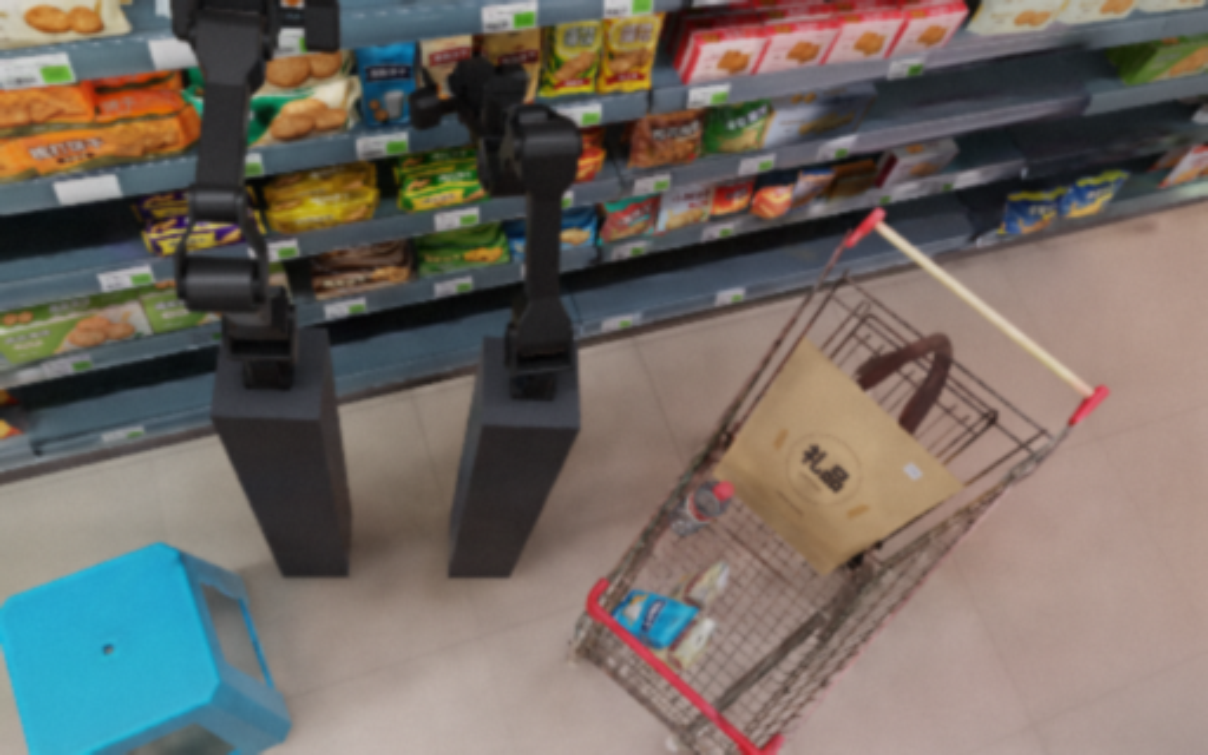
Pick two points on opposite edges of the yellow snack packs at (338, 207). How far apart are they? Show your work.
Physical size ≈ 19.2 cm
Edges: (266, 218), (379, 202)
Apparent size = √((379 − 266)² + (218 − 202)²) = 114 px
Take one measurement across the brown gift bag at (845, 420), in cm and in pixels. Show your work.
Physical size ≈ 36.1 cm
Edges: (785, 366), (938, 504)
Apparent size = √((938 − 785)² + (504 − 366)²) = 206 px
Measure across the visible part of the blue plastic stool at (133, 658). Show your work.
Physical size ≈ 30.4 cm
Edges: (101, 561), (160, 738)
Apparent size = √((160 − 101)² + (738 − 561)²) = 187 px
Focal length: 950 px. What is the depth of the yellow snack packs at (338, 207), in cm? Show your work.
Depth = focal length × physical size ÷ apparent size = 950 × 19.2 ÷ 114 = 160.0 cm
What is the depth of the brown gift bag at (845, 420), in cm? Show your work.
Depth = focal length × physical size ÷ apparent size = 950 × 36.1 ÷ 206 = 166.5 cm
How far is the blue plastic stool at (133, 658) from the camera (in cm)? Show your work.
Depth = focal length × physical size ÷ apparent size = 950 × 30.4 ÷ 187 = 154.4 cm
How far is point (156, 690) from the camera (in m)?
1.521
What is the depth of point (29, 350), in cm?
170.6
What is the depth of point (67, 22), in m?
1.140
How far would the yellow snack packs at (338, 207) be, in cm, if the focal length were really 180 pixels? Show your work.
Depth = focal length × physical size ÷ apparent size = 180 × 19.2 ÷ 114 = 30.3 cm
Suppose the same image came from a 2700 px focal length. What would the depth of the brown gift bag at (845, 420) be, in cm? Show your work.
Depth = focal length × physical size ÷ apparent size = 2700 × 36.1 ÷ 206 = 473.2 cm
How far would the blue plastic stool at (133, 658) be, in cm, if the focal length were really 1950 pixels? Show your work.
Depth = focal length × physical size ÷ apparent size = 1950 × 30.4 ÷ 187 = 317.0 cm
